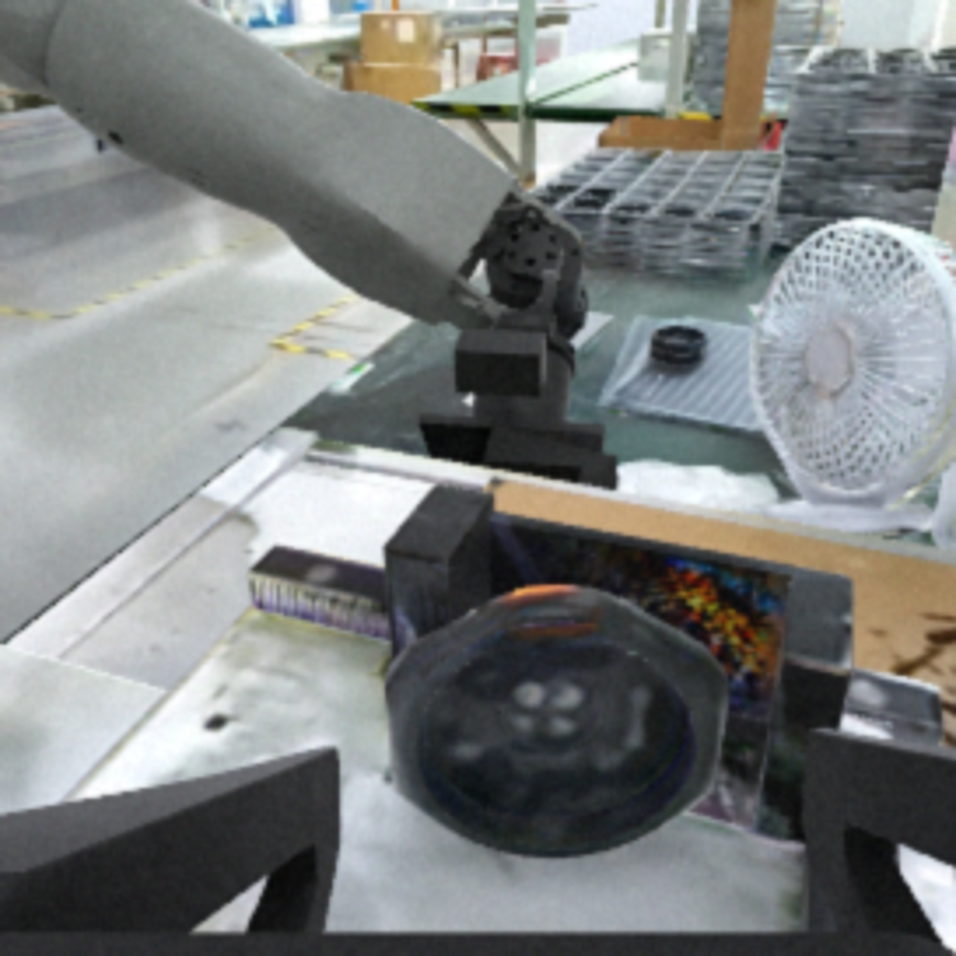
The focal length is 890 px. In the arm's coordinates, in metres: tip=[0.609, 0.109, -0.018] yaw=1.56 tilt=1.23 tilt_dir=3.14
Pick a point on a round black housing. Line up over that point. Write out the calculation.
Round black housing: at (586, 719)
Spot straight below the gripper: (564, 942)
Offset right in the picture ≈ 0.005 m
Offset up in the picture ≈ 0.022 m
Picture right, in the arm's axes = (cos(yaw), sin(yaw)) = (cos(1.56), sin(1.56)) = (0.011, 1.000)
Picture up, in the arm's axes = (-sin(yaw), cos(yaw)) = (-1.000, 0.011)
Move = offset right * picture right + offset up * picture up = 0.005 * (0.011, 1.000) + 0.022 * (-1.000, 0.011) = (-0.022, 0.005) m
New position = tip + move = (0.609, 0.109) + (-0.022, 0.005) = (0.587, 0.114) m
Length of the move = sqrt((-0.022)^2 + 0.005^2) = 0.023 m
Already lined up (within 0.02 m)? 0.023 >= 0.02, so no
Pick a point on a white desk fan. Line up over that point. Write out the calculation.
White desk fan: at (859, 320)
Spot straight below the gripper: (564, 942)
Offset right in the picture ≈ 0.177 m
Offset up in the picture ≈ 0.371 m
Picture right, in the arm's axes = (cos(yaw), sin(yaw)) = (cos(1.56), sin(1.56)) = (0.011, 1.000)
Picture up, in the arm's axes = (-sin(yaw), cos(yaw)) = (-1.000, 0.011)
Move = offset right * picture right + offset up * picture up = 0.177 * (0.011, 1.000) + 0.371 * (-1.000, 0.011) = (-0.369, 0.181) m
New position = tip + move = (0.609, 0.109) + (-0.369, 0.181) = (0.240, 0.290) m
Length of the move = sqrt((-0.369)^2 + 0.181^2) = 0.411 m
Already lined up (within 0.02 m)? 0.411 >= 0.02, so no
